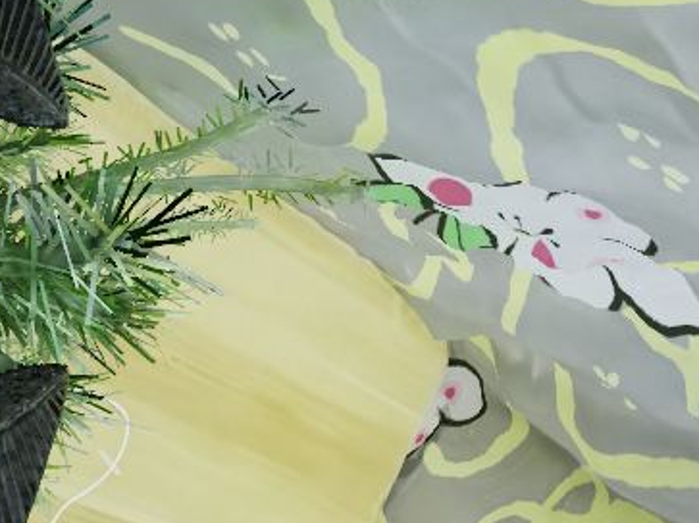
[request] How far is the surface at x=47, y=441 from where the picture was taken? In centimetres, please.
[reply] About 17.4 cm from the camera.
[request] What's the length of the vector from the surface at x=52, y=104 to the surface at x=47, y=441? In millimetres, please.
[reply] Around 68 mm, point to point.
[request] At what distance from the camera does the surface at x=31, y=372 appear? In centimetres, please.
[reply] 18.7 cm.
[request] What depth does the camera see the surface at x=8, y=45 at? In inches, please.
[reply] I'd estimate 6.2 in.
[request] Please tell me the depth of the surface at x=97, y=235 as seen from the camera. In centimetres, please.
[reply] It's roughly 17.3 cm from the lens.
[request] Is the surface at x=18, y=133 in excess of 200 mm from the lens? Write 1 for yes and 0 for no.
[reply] 1
